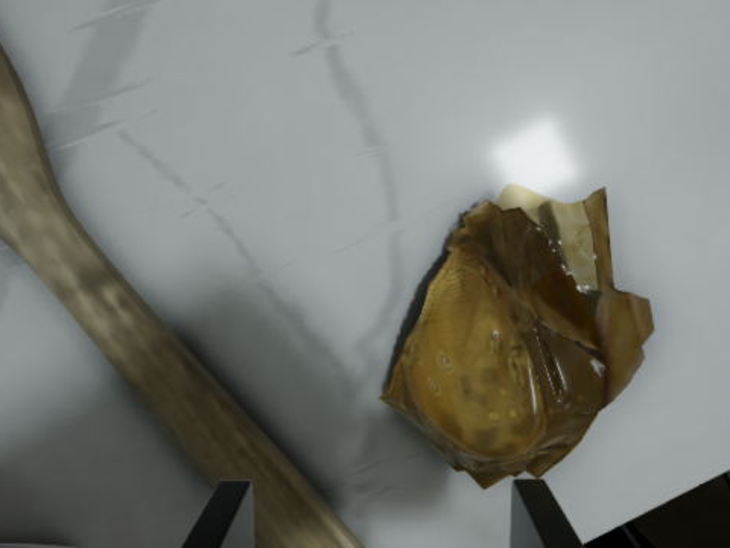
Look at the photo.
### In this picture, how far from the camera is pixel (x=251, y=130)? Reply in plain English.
It's 20.1 cm away.

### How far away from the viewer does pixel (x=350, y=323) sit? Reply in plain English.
The camera is 20.8 cm from pixel (x=350, y=323).

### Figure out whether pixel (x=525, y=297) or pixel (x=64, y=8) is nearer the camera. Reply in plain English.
The closer one is pixel (x=525, y=297).

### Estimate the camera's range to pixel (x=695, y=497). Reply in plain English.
Roughly 116.3 cm.

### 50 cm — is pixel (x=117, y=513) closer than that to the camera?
Yes

